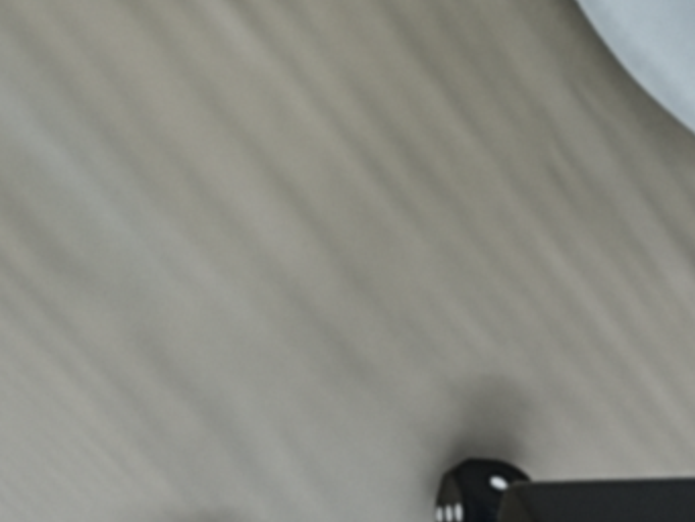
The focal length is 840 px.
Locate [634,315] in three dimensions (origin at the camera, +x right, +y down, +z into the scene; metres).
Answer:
(0.046, 0.008, 0.150)

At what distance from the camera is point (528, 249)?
0.460 feet

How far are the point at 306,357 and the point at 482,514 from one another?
37 millimetres

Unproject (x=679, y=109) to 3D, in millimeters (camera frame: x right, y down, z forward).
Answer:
(44, -21, 119)

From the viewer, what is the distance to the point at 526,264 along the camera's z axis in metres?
0.14

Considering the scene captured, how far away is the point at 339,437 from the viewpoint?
15.0 centimetres

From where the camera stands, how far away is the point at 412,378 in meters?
0.15

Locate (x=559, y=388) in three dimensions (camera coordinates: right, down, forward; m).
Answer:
(0.035, 0.021, 0.154)

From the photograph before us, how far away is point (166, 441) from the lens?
14.4cm

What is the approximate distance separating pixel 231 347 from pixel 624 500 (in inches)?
3.64

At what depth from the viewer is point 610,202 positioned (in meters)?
0.14

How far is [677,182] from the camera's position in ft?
0.46

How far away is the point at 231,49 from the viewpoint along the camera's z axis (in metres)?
0.12

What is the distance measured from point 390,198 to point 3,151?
59mm

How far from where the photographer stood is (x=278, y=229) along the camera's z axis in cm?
13.0
